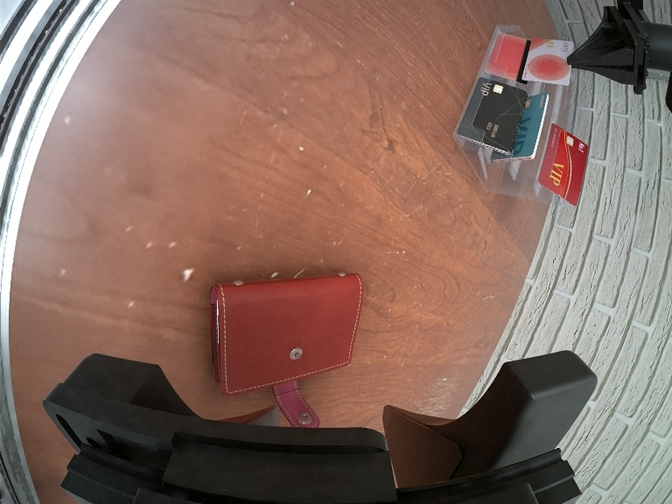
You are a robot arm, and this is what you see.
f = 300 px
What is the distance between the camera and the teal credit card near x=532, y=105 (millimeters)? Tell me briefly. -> It's 234 millimeters away.
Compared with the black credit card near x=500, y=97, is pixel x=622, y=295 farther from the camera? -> Yes
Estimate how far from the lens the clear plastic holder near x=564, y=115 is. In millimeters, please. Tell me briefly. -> 248 millimeters from the camera.
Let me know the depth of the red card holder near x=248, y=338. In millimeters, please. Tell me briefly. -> About 166 millimeters.
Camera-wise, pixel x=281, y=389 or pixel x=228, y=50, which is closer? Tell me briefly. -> The nearer one is pixel x=228, y=50.
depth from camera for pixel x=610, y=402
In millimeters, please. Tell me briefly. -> Roughly 344 millimeters from the viewpoint.
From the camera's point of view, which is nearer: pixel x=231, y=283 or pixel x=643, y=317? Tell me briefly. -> Pixel x=231, y=283 is closer.
